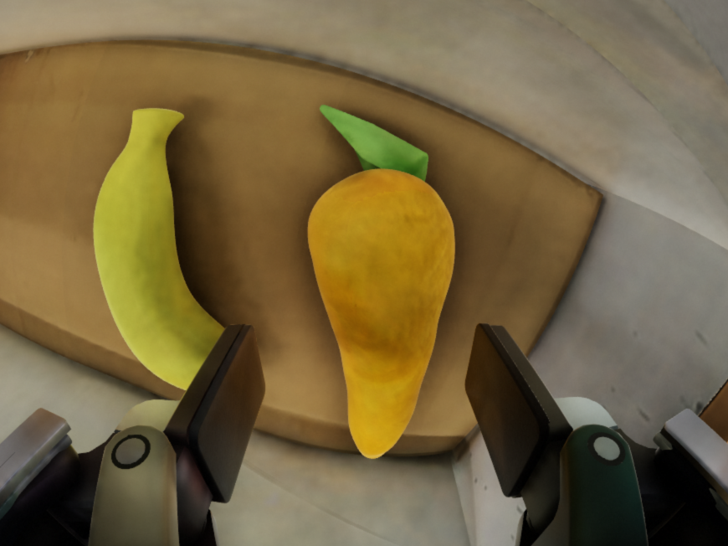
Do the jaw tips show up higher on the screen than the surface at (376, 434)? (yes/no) yes
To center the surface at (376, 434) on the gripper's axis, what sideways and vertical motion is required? right 0.2 inches, down 1.6 inches
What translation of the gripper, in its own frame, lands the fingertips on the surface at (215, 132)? left 1.9 inches, up 2.4 inches, forward 1.3 inches
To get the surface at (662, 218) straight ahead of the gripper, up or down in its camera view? up
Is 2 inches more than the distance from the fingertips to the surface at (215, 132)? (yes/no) no
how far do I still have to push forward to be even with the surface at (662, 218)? 0.3 inches
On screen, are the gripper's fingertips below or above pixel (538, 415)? above
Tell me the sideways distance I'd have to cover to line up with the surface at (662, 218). right 3.8 inches
